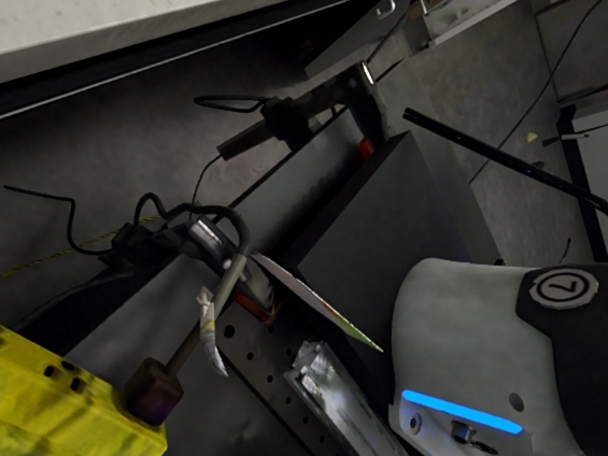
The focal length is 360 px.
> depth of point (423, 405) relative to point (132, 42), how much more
0.071 m.
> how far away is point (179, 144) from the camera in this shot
1.115 m.
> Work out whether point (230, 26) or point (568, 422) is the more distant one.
Point (230, 26).
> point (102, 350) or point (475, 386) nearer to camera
Point (102, 350).
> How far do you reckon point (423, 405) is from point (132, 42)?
0.323 m.
